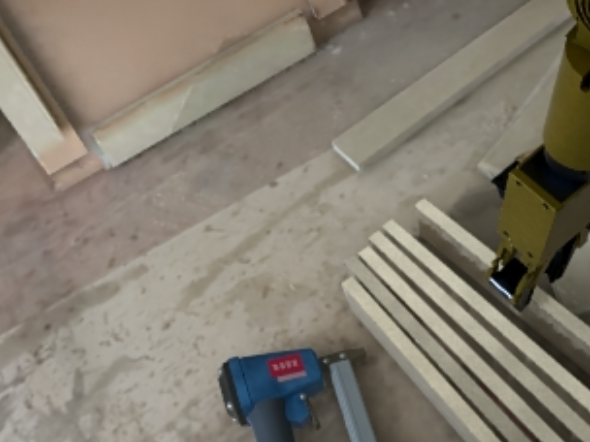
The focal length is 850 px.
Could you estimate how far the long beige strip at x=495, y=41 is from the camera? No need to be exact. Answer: 1.01 m
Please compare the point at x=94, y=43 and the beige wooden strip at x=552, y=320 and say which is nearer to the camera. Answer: The beige wooden strip at x=552, y=320
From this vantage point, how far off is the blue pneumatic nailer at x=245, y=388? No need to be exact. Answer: 0.79 m
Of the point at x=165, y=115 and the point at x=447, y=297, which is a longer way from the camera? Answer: The point at x=165, y=115
